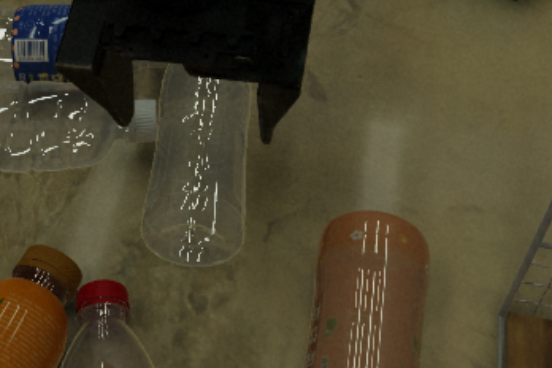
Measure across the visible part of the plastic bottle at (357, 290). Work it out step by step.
Actual span ≈ 6.3 cm
Opposite edges: (314, 286), (426, 298)
Span in the image = √((426 - 314)² + (298 - 286)²) = 113 px
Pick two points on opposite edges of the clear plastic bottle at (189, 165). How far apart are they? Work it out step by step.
Actual span ≈ 6.0 cm
Opposite edges: (153, 160), (245, 174)
Span in the image = √((245 - 153)² + (174 - 160)²) = 93 px
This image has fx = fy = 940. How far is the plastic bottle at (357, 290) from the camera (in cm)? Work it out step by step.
Depth = focal length · actual span / span in the image = 940 · 6.3 / 113 = 52.4 cm
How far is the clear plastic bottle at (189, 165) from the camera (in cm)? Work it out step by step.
Depth = focal length · actual span / span in the image = 940 · 6.0 / 93 = 60.6 cm
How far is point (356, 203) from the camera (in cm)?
63.6
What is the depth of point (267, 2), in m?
0.497
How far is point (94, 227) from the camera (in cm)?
64.0
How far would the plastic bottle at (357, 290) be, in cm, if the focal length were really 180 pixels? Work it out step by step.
Depth = focal length · actual span / span in the image = 180 · 6.3 / 113 = 10.0 cm
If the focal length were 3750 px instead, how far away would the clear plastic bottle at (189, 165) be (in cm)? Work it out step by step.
Depth = focal length · actual span / span in the image = 3750 · 6.0 / 93 = 241.9 cm
